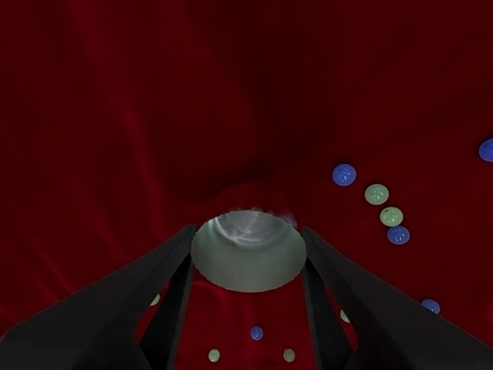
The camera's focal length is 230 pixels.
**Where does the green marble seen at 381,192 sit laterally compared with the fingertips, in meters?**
Right 0.083 meters

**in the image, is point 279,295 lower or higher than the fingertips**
Lower

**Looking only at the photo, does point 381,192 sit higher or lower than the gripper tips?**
Higher

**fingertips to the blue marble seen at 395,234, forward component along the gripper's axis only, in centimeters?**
~4.0 centimeters

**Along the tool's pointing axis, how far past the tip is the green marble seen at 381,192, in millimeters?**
~38 millimeters

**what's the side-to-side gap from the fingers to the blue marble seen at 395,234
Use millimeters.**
Right 106 millimeters

